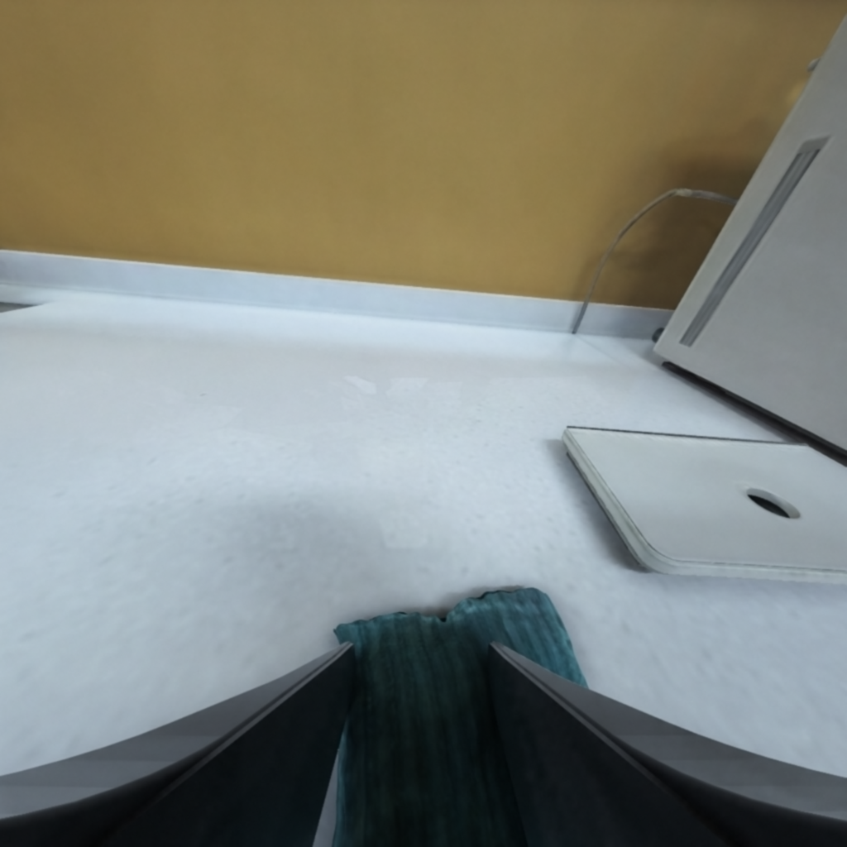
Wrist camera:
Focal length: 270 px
hand move to the white rectangular slab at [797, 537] (m; use signs: + is left and down and forward): (-0.180, -0.009, 0.047)
